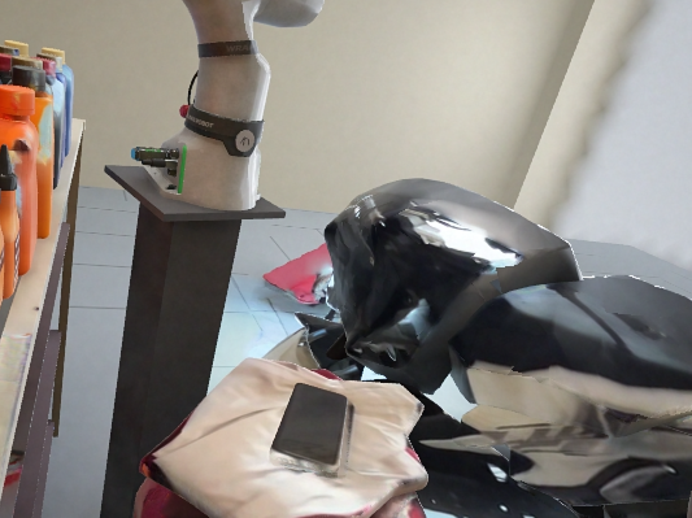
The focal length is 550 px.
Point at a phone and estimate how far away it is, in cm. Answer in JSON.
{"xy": [299, 426], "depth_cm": 67.5}
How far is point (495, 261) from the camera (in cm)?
131.4
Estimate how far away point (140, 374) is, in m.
1.018
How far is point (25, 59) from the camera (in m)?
0.765
